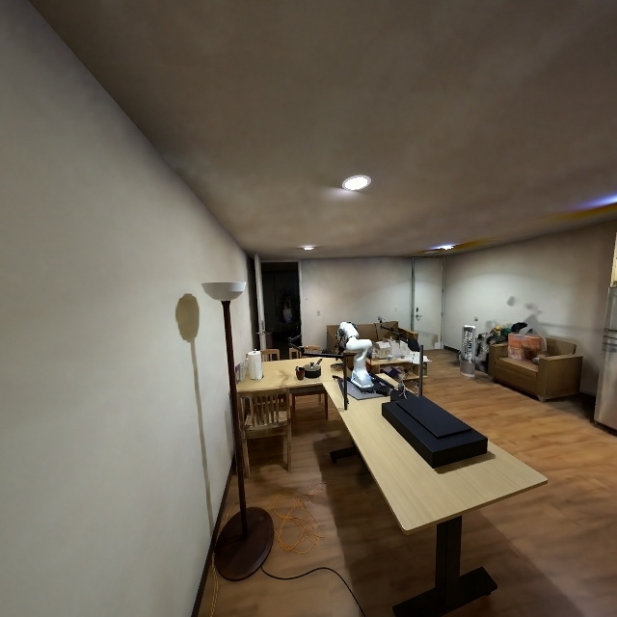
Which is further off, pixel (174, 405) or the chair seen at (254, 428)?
chair seen at (254, 428)
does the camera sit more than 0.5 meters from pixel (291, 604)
Yep.
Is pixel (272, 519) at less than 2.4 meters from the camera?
Yep.
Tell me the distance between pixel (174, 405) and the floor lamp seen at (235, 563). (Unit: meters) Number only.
1.20
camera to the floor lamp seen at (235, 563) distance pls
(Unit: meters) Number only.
1.24
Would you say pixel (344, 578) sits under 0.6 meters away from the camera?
Nope.
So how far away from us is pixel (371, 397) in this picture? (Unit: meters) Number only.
1.61
